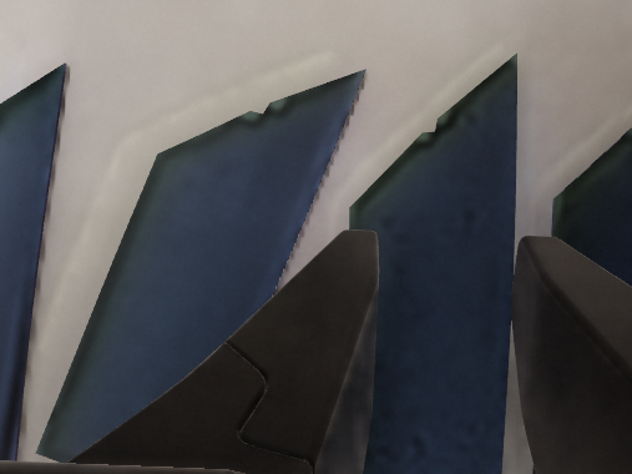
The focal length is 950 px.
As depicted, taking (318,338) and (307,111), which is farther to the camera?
(307,111)

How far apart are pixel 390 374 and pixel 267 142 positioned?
37 millimetres

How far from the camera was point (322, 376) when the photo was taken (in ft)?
0.24

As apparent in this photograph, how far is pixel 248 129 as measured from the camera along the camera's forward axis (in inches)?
5.32

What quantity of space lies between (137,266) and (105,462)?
0.08 metres

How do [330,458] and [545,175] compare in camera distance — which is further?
[545,175]

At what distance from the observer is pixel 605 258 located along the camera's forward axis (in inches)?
5.25

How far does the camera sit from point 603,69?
5.31 inches

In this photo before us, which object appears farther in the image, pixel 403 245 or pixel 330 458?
pixel 403 245

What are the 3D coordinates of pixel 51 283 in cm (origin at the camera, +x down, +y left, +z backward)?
(0.7, 3.8, -13.8)

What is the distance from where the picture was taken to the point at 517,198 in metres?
0.14

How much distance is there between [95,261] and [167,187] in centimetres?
1.5

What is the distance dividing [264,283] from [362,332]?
0.173 feet

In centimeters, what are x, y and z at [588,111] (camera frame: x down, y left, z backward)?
(-1.8, -3.9, -13.5)

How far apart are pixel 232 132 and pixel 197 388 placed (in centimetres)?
7.0

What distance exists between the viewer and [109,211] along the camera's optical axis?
13.8 cm

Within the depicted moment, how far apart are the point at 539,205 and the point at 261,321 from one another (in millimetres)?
65

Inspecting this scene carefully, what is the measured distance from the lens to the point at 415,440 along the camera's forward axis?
0.13m

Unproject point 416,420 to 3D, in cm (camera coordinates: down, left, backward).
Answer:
(2.6, -1.4, -13.4)

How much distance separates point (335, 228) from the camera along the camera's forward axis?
0.14m

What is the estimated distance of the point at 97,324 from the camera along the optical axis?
13.6 centimetres
